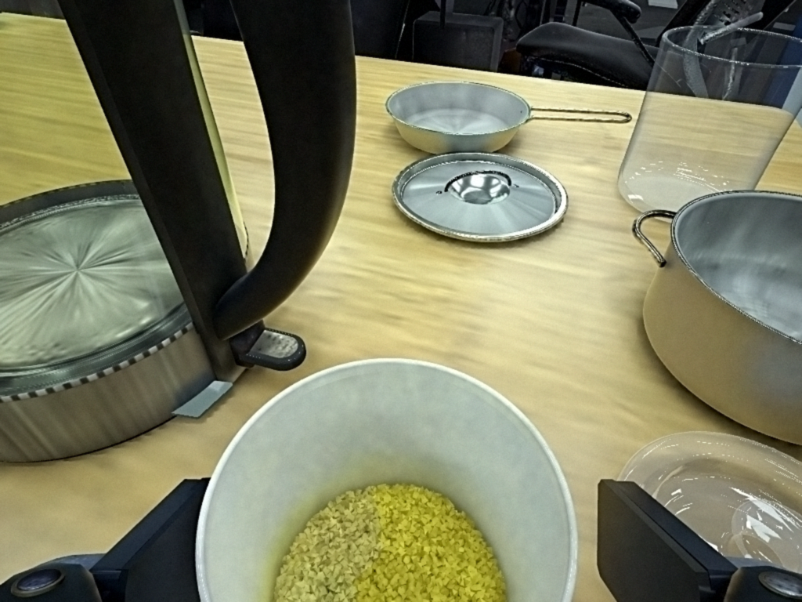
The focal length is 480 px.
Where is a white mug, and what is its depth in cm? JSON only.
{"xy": [399, 431], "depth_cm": 13.8}
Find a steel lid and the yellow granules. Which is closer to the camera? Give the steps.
Steel lid: at (453, 202), depth ≈ 32.5 cm
Yellow granules: at (450, 566), depth ≈ 13.7 cm
Compare the depths: 13.7 < 32.5
Closer: yellow granules
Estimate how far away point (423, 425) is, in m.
0.134
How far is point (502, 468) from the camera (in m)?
0.122
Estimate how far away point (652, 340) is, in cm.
22.6
